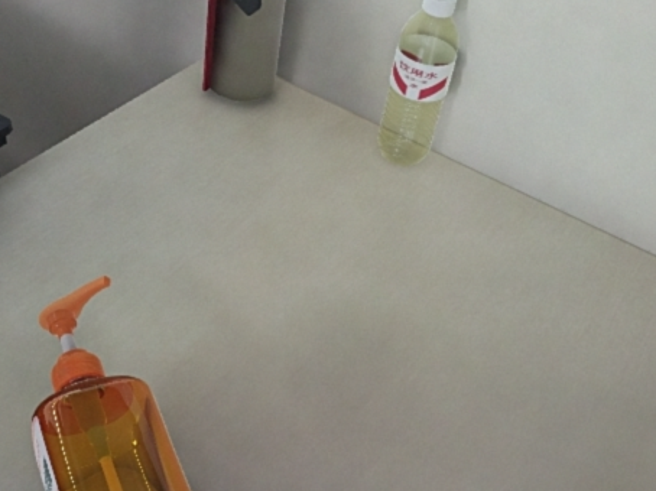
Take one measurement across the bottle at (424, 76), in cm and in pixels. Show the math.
True size ≈ 6.0 cm
Endpoints: (391, 69), (449, 83)
Size in the image = √((449 - 391)² + (83 - 69)²) = 60 px
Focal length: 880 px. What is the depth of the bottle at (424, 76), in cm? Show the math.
Depth = focal length × true size / size in the image = 880 × 6.0 / 60 = 88.0 cm
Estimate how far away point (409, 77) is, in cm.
88.6
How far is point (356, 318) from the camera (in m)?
0.782
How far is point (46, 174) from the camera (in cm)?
86.1
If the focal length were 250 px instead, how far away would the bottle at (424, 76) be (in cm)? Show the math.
Depth = focal length × true size / size in the image = 250 × 6.0 / 60 = 25.0 cm
